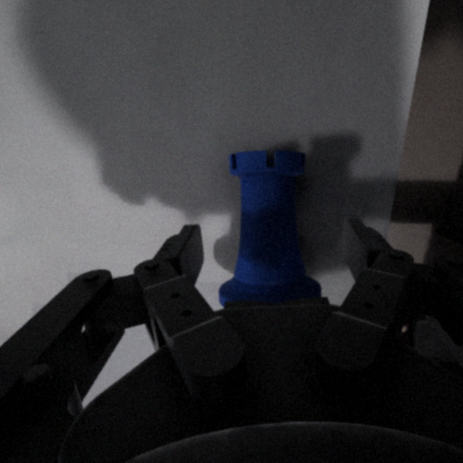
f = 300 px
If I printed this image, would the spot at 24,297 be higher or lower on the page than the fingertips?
The spot at 24,297 is lower in the image.
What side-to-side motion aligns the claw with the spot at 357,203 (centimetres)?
6 cm right, roughly.
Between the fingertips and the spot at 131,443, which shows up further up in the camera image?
In the camera image, the fingertips appear further up.
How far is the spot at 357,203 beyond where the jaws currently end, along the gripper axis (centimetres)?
4 cm or so.
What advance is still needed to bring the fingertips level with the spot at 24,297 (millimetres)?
Something like 29 mm.
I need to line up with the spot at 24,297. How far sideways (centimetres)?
16 cm left or so.
